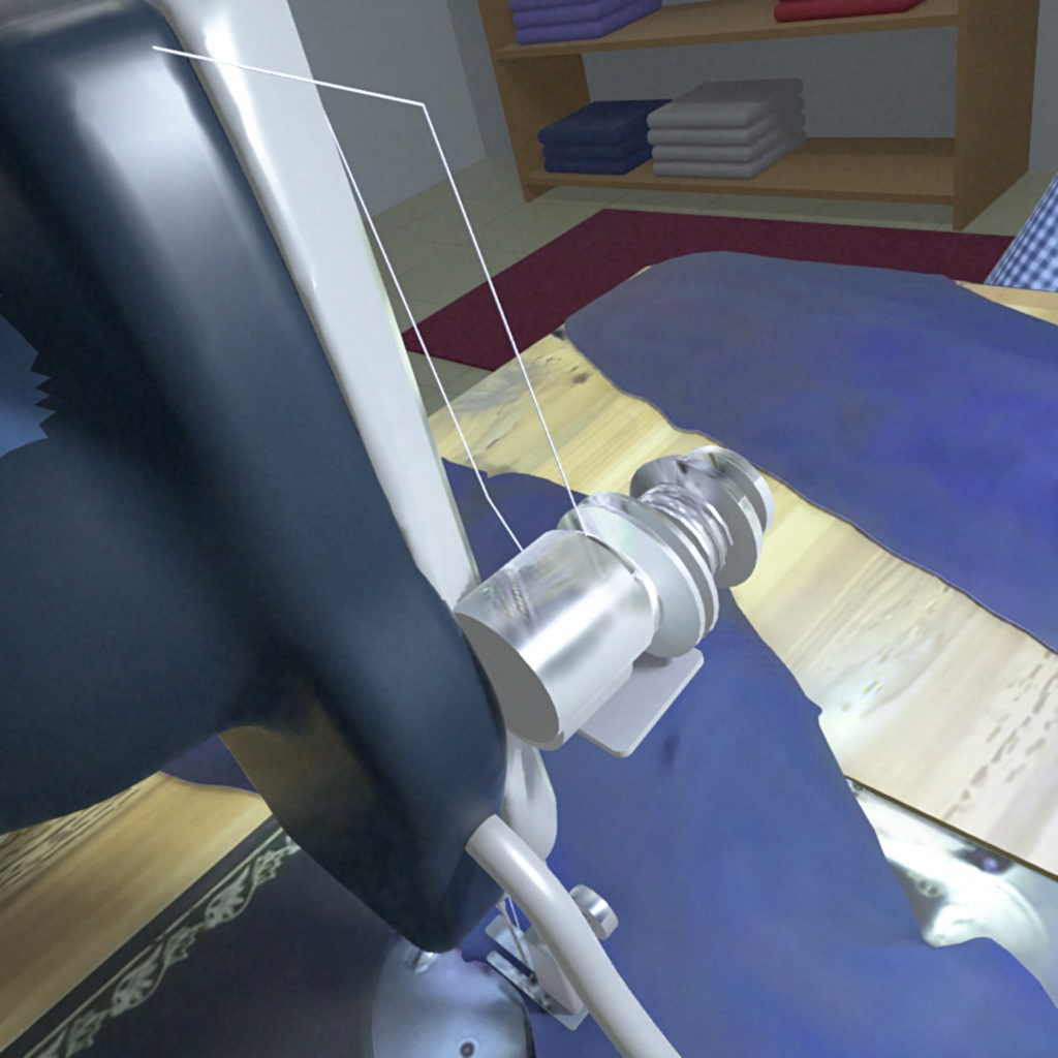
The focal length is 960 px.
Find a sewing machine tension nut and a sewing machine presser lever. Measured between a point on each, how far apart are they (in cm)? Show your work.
Sewing machine tension nut: pixel (720, 486), depth ≈ 13.0 cm
Sewing machine presser lever: pixel (576, 966), depth ≈ 12.1 cm
Gap in the image plane ≈ 6.4 cm
Depth gap = 13.0 - 12.1 = 0.9 cm
Distance = √(gap in the image plane² + depth gap²) = √(6.4² + 0.9²) = 6.5 cm
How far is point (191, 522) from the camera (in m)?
0.088
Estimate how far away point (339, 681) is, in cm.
9.8
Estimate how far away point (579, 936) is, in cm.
12.0
